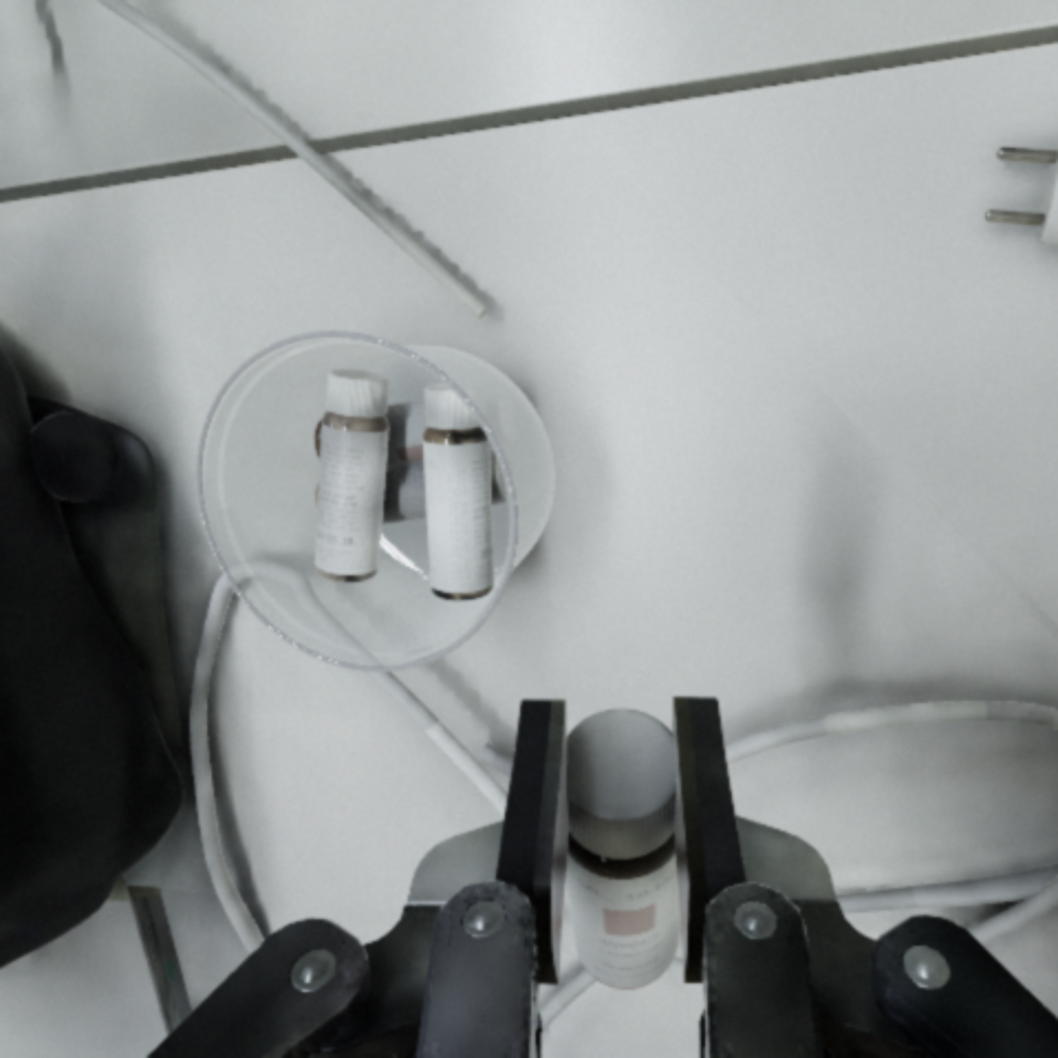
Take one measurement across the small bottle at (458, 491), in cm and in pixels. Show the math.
Real size: about 2.3 cm
Opposite edges: (425, 493), (491, 491)
Apparent size = sqrt((491 - 425)^2 + (493 - 491)^2) = 66 px
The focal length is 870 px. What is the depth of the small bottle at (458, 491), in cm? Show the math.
Depth = focal length * real size / apparent size = 870 * 2.3 / 66 = 30.3 cm
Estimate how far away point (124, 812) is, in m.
0.392
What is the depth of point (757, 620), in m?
0.351
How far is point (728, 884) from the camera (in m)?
0.112
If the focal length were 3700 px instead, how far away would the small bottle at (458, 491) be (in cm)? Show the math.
Depth = focal length * real size / apparent size = 3700 * 2.3 / 66 = 128.9 cm
